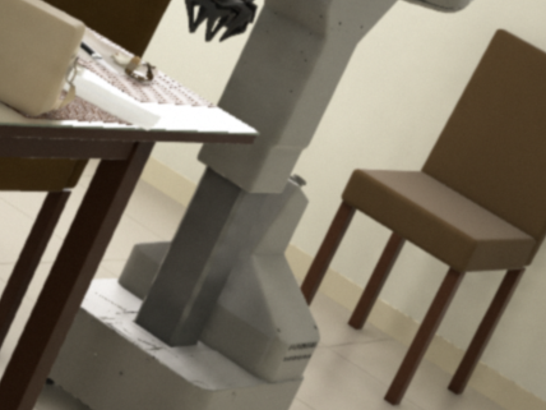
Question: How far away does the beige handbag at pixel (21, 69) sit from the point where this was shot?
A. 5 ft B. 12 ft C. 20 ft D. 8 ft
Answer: B

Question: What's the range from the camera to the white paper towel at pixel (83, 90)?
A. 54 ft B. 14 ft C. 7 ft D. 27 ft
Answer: B

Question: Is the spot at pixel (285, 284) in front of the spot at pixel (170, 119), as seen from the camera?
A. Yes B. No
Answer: B

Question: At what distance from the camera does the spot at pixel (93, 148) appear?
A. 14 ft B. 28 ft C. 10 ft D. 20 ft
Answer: A

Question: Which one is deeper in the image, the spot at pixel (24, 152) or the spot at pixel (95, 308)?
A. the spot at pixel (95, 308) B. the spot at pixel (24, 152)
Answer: A

